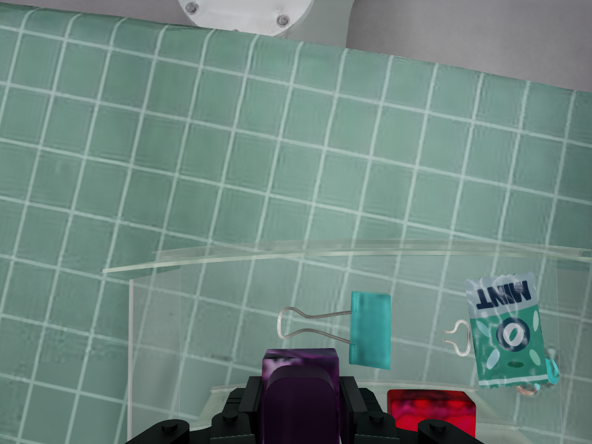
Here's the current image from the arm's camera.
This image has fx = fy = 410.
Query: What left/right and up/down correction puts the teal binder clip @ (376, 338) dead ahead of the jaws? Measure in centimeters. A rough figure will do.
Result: 4 cm to the right, 2 cm up
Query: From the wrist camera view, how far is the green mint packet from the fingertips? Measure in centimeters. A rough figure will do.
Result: 10 cm
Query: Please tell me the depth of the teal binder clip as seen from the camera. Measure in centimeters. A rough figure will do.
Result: 19 cm
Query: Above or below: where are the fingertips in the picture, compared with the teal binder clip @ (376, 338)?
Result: below
